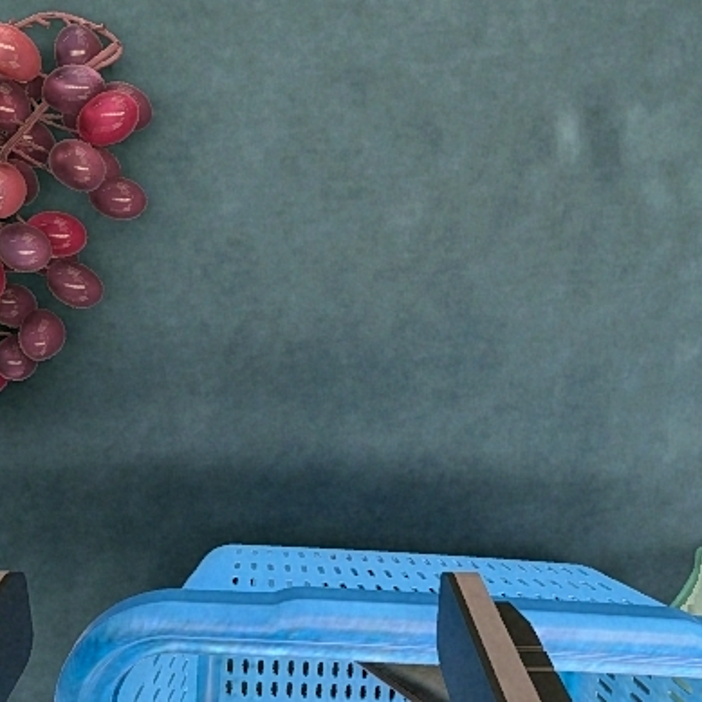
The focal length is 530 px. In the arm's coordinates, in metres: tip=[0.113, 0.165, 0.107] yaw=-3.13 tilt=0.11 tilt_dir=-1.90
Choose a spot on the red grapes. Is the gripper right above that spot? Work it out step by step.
Red grapes: pixel (0, 183)
Where the gripper would land: (257, 404)
Offset right in the image ≈ -0.091 m
Offset up in the image ≈ 0.097 m
Image right, in the arm's axes = (cos(yaw), sin(yaw)) = (cos(-3.13), sin(-3.13)) = (-1.000, -0.012)
Image up, in the arm's axes = (-sin(yaw), cos(yaw)) = (0.012, -1.000)
Move = offset right · image right + offset up · image up = -0.091 · (-1.000, -0.012) + 0.097 · (0.012, -1.000) = (0.092, -0.096) m
Goal = tip + move = (0.113, 0.165) + (0.092, -0.096) = (0.205, 0.069) m
Length of the move = √(0.092² + (-0.096)²) = 0.133 m
Lined up (within 0.02 m)? 0.133 ≥ 0.02, so no
